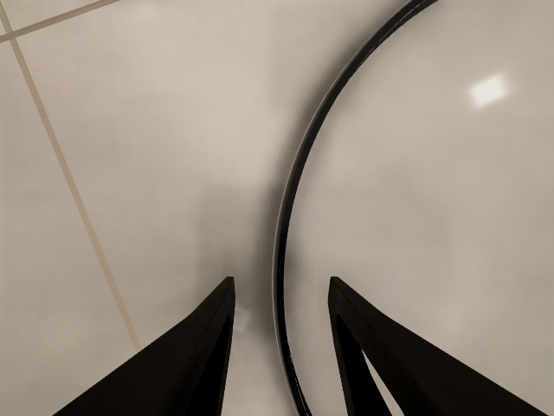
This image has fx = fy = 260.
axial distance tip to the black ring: 56 mm
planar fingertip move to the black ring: right by 54 mm / up by 104 mm
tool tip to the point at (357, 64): 102 mm
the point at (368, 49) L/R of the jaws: right
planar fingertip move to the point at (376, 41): right by 43 mm / up by 94 mm
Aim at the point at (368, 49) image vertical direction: up
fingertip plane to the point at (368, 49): 49 mm
